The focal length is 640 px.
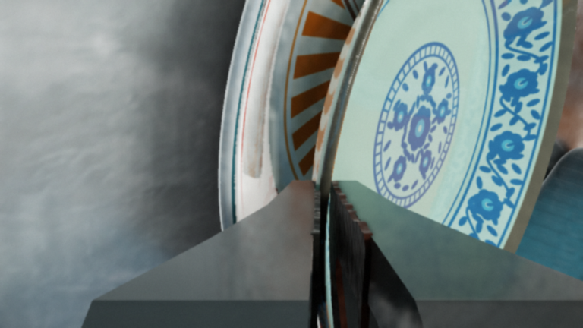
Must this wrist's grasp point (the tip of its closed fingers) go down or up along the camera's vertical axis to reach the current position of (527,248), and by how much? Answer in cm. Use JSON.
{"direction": "down", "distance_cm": 3.9}

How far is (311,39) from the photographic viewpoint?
0.15 m

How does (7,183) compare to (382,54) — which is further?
(382,54)

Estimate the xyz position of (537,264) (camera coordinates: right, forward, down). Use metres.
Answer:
(0.028, 0.073, 0.011)

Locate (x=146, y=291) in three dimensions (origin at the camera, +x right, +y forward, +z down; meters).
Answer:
(-0.014, 0.064, 0.013)

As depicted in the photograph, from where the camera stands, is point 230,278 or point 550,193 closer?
point 230,278

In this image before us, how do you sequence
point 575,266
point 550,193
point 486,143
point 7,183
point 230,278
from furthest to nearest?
point 550,193
point 575,266
point 486,143
point 7,183
point 230,278

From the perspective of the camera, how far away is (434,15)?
176 millimetres

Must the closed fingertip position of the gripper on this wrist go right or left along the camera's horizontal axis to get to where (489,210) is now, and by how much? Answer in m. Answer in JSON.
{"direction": "right", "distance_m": 0.063}

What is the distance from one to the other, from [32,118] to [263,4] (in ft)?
0.14

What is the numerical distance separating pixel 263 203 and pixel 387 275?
81 millimetres

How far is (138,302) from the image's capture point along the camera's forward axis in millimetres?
61

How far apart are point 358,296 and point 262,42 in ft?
0.18

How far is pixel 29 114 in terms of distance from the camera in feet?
0.36

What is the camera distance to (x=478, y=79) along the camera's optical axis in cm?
21.2

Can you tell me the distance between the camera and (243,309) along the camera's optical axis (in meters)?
0.06

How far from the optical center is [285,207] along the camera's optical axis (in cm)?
10.4

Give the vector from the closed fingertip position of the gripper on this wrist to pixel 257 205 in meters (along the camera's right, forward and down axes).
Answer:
(-0.015, 0.010, 0.000)

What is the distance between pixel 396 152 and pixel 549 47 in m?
0.08

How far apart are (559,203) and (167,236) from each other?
0.30 metres

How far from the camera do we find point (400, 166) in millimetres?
184

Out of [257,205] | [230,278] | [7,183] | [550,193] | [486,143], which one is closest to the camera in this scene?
[230,278]

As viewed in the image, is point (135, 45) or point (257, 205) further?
point (257, 205)

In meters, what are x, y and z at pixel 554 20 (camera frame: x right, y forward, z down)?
(0.087, 0.213, -0.048)

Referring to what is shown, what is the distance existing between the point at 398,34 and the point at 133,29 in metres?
0.07

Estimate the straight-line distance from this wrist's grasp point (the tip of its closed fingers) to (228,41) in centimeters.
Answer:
4.2

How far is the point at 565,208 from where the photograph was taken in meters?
0.38
